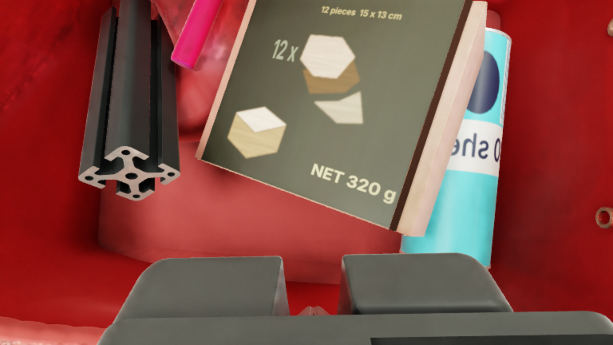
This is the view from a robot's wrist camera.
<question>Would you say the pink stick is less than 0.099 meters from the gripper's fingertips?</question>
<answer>No.</answer>
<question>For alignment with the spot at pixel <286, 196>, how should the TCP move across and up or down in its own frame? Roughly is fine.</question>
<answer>Left: 0.02 meters / down: 0.03 meters.</answer>
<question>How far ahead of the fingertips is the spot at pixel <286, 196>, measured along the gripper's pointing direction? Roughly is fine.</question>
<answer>0.15 meters.</answer>
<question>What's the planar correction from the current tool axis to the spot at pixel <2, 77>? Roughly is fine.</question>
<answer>Left: 0.19 meters / up: 0.08 meters.</answer>
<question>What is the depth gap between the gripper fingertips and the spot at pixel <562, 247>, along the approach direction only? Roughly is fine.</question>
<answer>0.06 meters.</answer>
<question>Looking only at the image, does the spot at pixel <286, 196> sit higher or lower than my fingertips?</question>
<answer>Higher.</answer>
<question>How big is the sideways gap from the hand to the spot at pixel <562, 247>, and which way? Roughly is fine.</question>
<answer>Right: 0.15 meters.</answer>
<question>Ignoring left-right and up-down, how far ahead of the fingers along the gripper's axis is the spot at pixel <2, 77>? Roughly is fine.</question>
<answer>0.11 meters.</answer>
